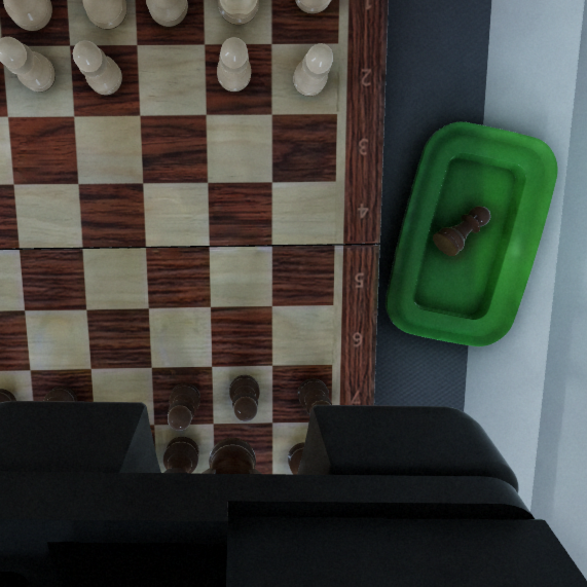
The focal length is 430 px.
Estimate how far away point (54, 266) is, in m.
0.21
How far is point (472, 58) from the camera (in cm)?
22.2
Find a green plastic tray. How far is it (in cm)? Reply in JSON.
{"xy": [484, 157], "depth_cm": 22.1}
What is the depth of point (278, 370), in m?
0.22
